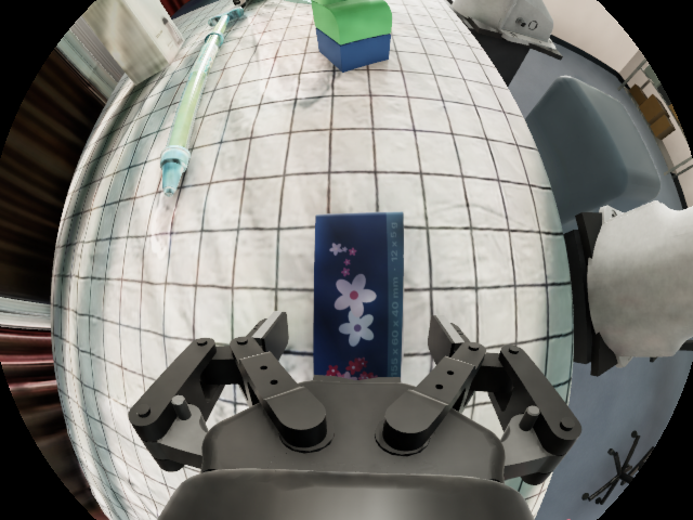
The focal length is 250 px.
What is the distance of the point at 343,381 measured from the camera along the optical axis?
0.260 feet

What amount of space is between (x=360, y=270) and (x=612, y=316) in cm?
24.4

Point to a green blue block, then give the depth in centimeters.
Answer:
(368, 54), 20.6 centimeters

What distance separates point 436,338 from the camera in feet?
0.405

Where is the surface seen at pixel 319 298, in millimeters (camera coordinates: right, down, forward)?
(-15, 22, 139)

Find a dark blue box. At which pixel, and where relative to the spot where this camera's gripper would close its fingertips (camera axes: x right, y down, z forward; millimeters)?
(370, 290), offset (6, -22, -9)

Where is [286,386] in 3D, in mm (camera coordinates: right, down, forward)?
(-18, 37, 66)

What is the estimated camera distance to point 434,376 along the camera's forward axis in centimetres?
7.0

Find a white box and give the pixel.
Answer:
[144,64]

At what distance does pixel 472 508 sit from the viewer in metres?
0.016

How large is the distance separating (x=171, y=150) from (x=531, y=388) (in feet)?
0.974

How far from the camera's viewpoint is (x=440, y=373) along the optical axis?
2.81 inches

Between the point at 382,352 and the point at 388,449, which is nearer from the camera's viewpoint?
the point at 388,449

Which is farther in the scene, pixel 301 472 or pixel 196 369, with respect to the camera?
pixel 196 369

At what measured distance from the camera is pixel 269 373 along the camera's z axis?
72mm

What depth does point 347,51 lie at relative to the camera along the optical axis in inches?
7.58

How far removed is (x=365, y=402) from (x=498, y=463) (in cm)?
4.3

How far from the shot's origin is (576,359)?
168 millimetres

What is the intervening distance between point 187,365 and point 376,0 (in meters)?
0.324

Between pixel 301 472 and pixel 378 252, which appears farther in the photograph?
pixel 378 252
